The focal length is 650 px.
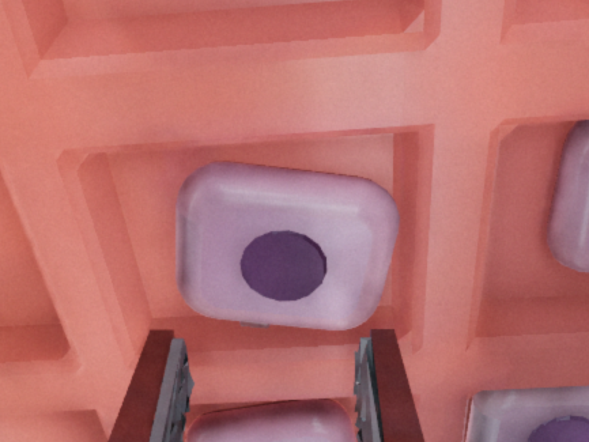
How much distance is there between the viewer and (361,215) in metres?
0.130

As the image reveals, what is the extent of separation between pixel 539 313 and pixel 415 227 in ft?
0.140

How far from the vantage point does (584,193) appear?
0.418 feet

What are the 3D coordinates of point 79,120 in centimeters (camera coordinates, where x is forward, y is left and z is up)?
(12.0, 3.8, 1.7)

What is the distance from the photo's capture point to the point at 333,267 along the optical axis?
0.448 ft

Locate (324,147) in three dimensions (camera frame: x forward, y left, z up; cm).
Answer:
(13.4, -0.6, 1.4)

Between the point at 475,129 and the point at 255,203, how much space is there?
0.142 feet

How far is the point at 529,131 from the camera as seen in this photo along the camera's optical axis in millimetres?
132

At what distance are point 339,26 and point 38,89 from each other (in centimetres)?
5.3

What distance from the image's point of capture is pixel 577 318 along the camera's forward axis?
150 mm

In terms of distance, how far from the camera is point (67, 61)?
0.116 meters

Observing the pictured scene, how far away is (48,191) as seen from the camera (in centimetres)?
12.7

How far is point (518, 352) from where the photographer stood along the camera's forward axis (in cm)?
14.8

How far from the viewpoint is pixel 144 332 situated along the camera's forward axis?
156 millimetres

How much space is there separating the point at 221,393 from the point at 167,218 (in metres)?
0.045

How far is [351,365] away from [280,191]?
0.048 metres

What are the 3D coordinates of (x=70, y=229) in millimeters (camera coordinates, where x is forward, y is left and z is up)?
(132, 45, -2)
